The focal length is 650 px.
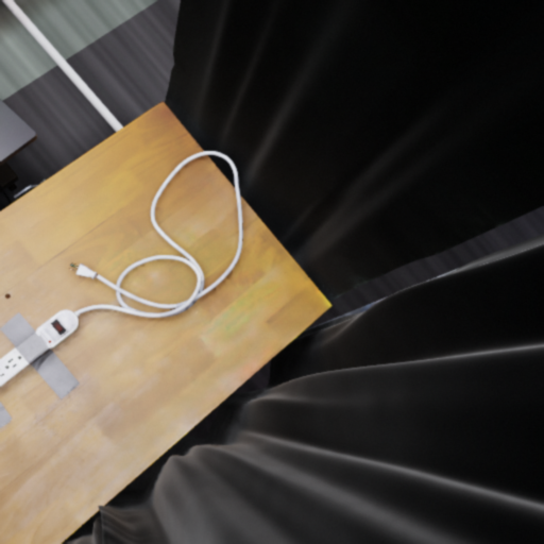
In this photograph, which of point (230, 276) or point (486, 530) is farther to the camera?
point (230, 276)

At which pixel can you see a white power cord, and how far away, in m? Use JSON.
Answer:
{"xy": [180, 306], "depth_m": 1.350}

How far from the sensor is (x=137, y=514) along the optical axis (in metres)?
1.209

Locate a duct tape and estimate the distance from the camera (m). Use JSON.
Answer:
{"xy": [48, 360], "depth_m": 1.298}

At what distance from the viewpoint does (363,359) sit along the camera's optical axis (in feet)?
3.832

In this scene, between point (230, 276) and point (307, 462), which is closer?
point (307, 462)

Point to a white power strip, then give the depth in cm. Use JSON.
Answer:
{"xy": [68, 321], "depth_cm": 129.1}

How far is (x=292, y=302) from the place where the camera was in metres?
1.428

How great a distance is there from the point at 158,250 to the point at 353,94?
614 millimetres

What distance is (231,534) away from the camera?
23.17 inches

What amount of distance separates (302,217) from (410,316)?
499 mm

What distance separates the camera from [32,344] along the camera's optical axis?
1272mm

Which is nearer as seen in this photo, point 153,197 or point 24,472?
point 24,472

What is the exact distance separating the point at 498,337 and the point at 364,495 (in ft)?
0.851

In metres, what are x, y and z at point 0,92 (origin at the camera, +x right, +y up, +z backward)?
(-0.894, 0.590, -2.131)

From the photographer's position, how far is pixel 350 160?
1.090m

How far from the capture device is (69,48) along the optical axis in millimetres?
2209

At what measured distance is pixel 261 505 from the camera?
2.394 feet

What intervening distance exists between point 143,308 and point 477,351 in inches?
30.71

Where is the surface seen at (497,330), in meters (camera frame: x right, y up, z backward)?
(0.259, -0.068, -0.743)
